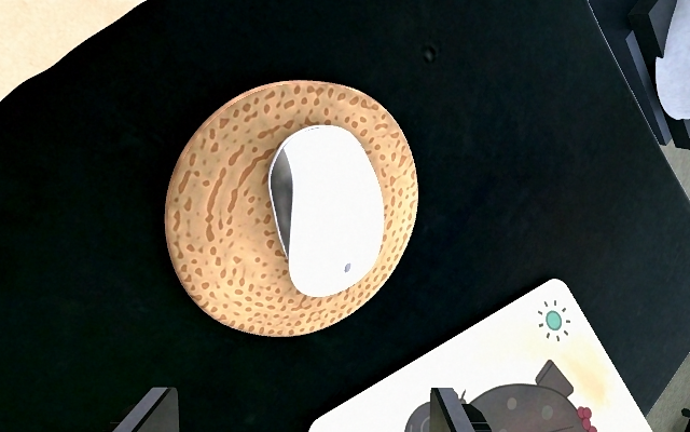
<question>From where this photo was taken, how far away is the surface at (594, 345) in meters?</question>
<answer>~0.375 m.</answer>
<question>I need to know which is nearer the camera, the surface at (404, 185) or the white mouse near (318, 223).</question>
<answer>The white mouse near (318, 223).</answer>
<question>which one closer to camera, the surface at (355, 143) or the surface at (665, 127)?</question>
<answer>The surface at (355, 143).</answer>
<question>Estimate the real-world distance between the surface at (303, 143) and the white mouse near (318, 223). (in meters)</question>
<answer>~0.041 m.</answer>
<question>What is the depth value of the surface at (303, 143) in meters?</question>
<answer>~0.219 m.</answer>
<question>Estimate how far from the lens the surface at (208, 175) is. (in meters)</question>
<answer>~0.216 m.</answer>
